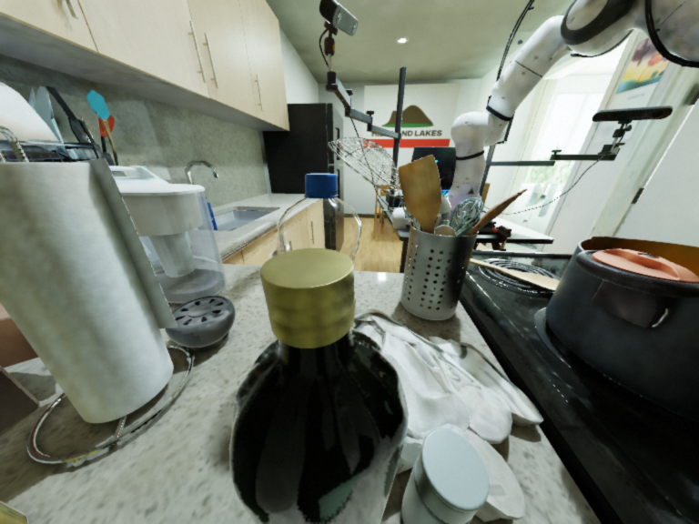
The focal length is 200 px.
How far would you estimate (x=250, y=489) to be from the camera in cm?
7.1

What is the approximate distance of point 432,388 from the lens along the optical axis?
242 millimetres

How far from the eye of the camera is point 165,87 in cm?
88.1

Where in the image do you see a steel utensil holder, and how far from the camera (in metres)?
(457, 243), 0.340 metres

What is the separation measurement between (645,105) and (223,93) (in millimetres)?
2756

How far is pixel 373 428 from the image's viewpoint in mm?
78

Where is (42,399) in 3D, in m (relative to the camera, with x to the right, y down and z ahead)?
(-0.409, 0.184, 0.270)

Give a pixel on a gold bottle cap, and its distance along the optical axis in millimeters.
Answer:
[319, 285], 59 millimeters

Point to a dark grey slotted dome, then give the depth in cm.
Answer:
[198,319], 32.4 cm

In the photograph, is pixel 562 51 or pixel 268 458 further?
pixel 562 51

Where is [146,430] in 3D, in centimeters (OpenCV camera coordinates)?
(-24.0, 19.9, 23.9)

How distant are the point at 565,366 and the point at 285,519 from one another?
37.2 cm

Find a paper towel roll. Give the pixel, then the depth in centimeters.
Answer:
(93, 245), 18.9 centimeters

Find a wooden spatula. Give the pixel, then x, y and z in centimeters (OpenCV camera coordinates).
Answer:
(426,209), at (13.3, -9.1, 35.1)

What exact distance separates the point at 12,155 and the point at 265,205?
1.091 metres

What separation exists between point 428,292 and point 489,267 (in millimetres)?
228

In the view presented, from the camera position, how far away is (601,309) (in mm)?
239

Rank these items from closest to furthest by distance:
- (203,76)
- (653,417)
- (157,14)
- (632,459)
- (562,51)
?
(632,459)
(653,417)
(562,51)
(157,14)
(203,76)

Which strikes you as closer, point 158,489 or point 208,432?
point 158,489

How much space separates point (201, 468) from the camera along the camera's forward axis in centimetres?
21.0

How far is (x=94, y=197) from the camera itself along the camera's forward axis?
0.188 meters

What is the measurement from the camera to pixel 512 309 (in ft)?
1.244
